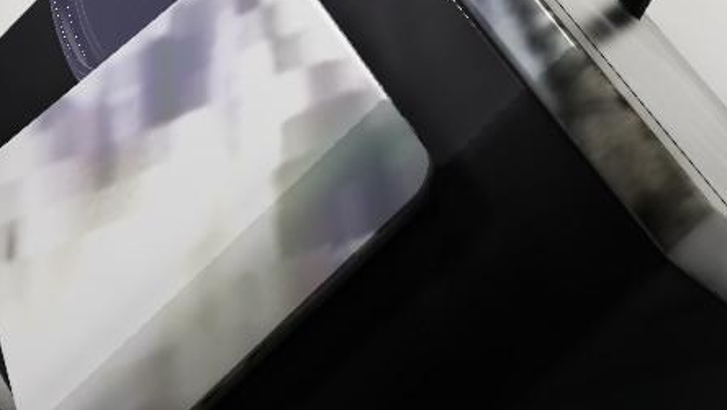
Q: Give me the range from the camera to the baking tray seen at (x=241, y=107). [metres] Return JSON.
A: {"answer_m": 2.07}
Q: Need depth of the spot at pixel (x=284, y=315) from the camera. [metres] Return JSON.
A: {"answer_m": 1.98}
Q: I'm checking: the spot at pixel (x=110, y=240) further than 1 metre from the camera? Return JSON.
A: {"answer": true}
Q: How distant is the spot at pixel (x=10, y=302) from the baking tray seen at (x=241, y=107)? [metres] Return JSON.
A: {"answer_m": 0.18}
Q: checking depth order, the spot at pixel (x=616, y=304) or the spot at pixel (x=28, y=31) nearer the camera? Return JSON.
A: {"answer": "spot at pixel (x=616, y=304)"}
